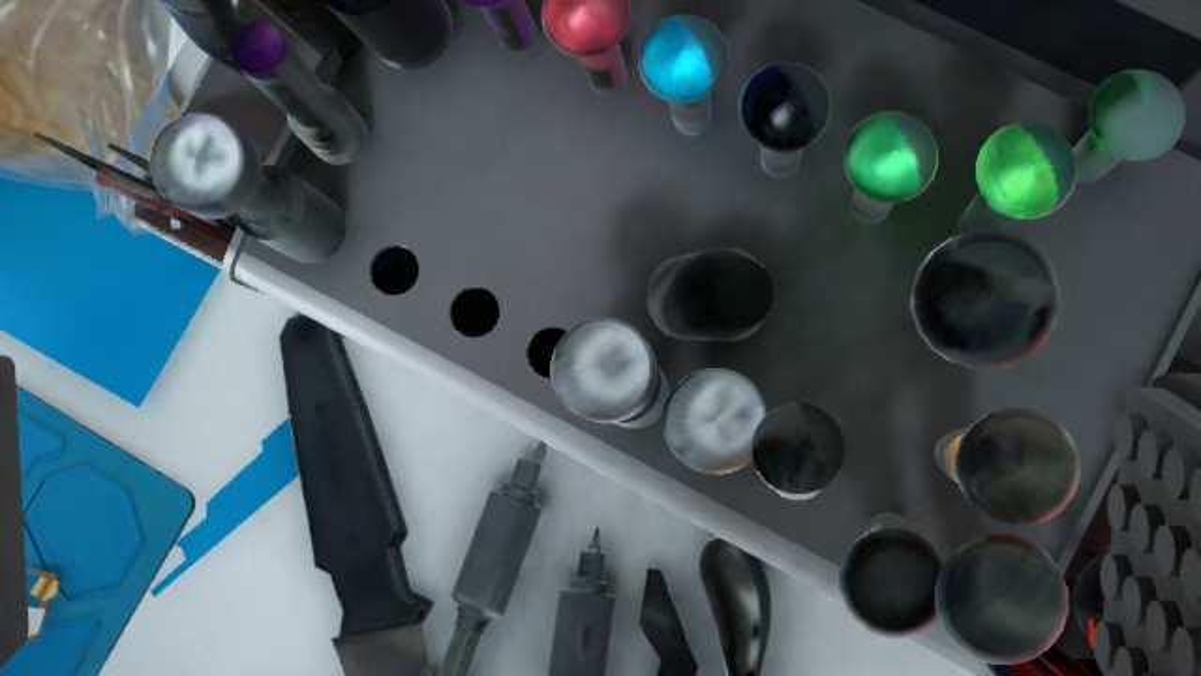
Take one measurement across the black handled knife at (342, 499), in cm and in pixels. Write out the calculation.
Physical size ~ 2.5 cm
Edges: (306, 509), (393, 487)
Apparent size = sqrt((393 - 306)**2 + (509 - 487)**2) = 90 px
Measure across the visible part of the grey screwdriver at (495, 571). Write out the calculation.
Physical size ~ 1.6 cm
Edges: (463, 560), (517, 580)
Apparent size = sqrt((517 - 463)**2 + (580 - 560)**2) = 58 px
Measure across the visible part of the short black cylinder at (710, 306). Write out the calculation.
Physical size ~ 1.8 cm
Edges: (710, 250), (710, 339)
Apparent size = 339 - 250 = 89 px
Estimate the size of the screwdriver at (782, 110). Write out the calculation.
Physical size ~ 1.7 cm
Edges: (758, 144), (812, 69)
Apparent size = sqrt((812 - 758)**2 + (144 - 69)**2) = 92 px
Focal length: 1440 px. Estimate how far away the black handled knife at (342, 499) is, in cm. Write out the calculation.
Distance = focal length * physical size / apparent size = 1440 * 2.5 / 90 = 40.0 cm
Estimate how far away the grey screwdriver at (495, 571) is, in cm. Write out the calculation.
Distance = focal length * physical size / apparent size = 1440 * 1.6 / 58 = 39.7 cm
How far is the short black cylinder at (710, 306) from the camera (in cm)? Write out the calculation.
Distance = focal length * physical size / apparent size = 1440 * 1.8 / 89 = 29.1 cm
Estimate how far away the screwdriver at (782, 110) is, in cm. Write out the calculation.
Distance = focal length * physical size / apparent size = 1440 * 1.7 / 92 = 26.6 cm
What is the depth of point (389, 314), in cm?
31.9
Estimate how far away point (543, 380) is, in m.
0.31
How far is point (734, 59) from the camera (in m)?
0.32
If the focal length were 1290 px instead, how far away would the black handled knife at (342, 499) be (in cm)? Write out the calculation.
Distance = focal length * physical size / apparent size = 1290 * 2.5 / 90 = 35.8 cm
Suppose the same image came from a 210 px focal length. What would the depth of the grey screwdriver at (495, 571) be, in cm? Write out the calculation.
Distance = focal length * physical size / apparent size = 210 * 1.6 / 58 = 5.8 cm
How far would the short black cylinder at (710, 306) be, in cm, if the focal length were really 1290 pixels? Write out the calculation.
Distance = focal length * physical size / apparent size = 1290 * 1.8 / 89 = 26.1 cm
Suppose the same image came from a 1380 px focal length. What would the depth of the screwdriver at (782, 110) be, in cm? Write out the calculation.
Distance = focal length * physical size / apparent size = 1380 * 1.7 / 92 = 25.5 cm
